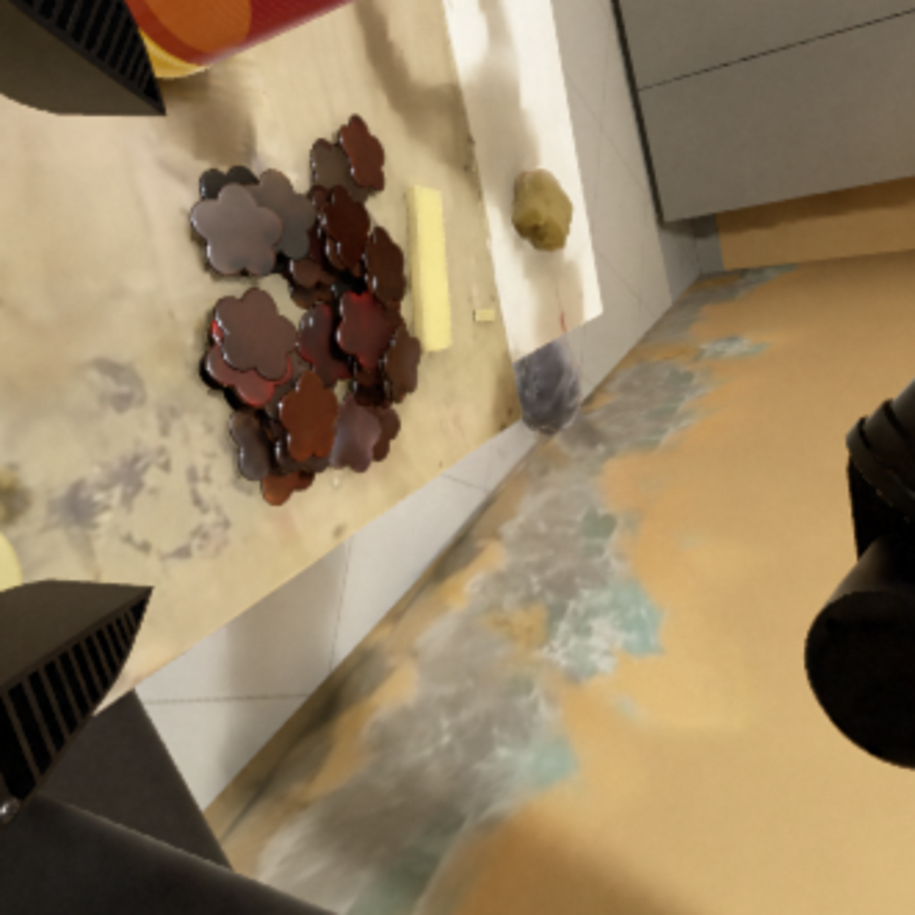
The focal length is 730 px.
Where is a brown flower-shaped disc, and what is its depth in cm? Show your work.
Location: (310, 435)
Edges: (298, 376), (321, 458)
Size in pixels = √((321 − 298)² + (458 − 376)²) = 85 px
Actual size ≈ 4.0 cm
Depth = focal length × actual size ÷ size in pixels = 730 × 4.0 ÷ 85 = 34.4 cm
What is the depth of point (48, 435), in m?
0.249
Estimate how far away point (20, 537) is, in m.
0.240
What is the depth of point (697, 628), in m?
1.065
